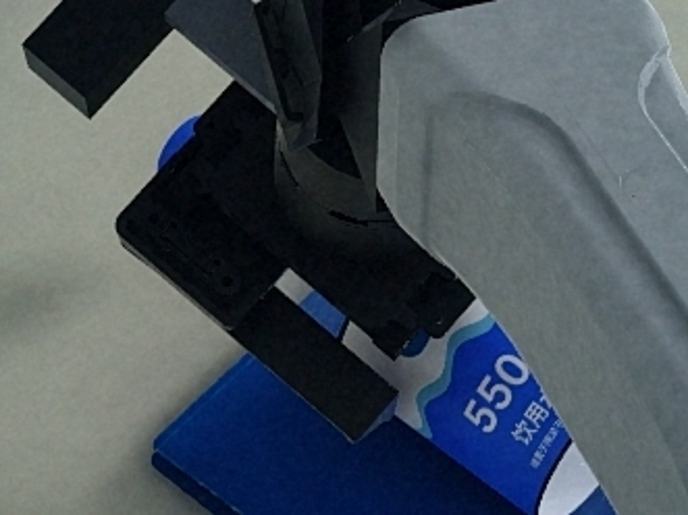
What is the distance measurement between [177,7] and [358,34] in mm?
167

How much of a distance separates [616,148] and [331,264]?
0.774 ft

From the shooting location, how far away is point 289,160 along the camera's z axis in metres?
0.715

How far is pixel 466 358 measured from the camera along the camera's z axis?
83.9 cm

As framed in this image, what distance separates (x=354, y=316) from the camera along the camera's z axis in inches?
30.41

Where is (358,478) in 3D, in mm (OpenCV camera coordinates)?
(5, 76, 876)

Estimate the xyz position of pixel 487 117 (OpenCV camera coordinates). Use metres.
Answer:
(0.031, -0.031, 0.561)

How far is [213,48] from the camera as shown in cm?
75.5

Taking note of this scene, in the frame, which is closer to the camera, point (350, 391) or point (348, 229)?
point (348, 229)

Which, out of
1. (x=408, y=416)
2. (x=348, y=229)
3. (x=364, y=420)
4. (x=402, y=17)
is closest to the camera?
(x=402, y=17)

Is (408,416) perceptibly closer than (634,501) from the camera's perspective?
No

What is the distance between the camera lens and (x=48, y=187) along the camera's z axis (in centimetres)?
95.4

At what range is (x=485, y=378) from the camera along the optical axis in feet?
2.741

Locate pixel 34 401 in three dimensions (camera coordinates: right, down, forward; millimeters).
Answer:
(-109, 51, 900)

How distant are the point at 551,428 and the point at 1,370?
0.206 meters

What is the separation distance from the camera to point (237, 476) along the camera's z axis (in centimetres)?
87.4

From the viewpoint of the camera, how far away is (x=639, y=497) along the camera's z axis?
519 millimetres

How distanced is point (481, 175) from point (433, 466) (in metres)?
0.331

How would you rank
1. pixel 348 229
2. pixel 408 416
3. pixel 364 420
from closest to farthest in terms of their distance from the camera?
pixel 348 229
pixel 364 420
pixel 408 416

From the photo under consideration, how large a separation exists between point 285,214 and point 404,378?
0.321ft

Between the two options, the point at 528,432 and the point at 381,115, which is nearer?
the point at 381,115

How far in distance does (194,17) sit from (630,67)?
0.713 feet

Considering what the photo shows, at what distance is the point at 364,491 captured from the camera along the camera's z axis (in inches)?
34.37
